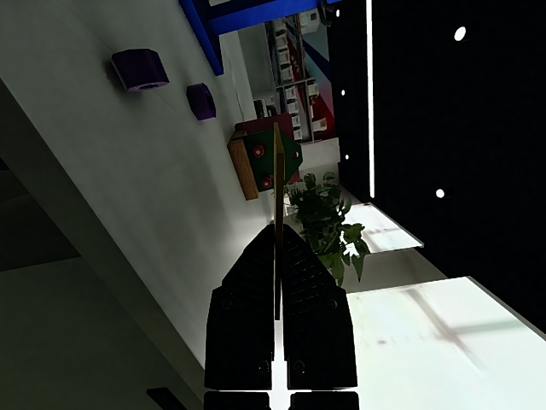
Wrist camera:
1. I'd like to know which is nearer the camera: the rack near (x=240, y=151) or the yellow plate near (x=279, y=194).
It's the yellow plate.
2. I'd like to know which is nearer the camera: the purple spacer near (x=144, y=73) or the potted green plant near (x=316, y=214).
It's the purple spacer.
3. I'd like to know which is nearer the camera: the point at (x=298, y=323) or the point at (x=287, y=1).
It's the point at (x=298, y=323).
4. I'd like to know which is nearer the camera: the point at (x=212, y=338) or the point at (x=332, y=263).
It's the point at (x=212, y=338).
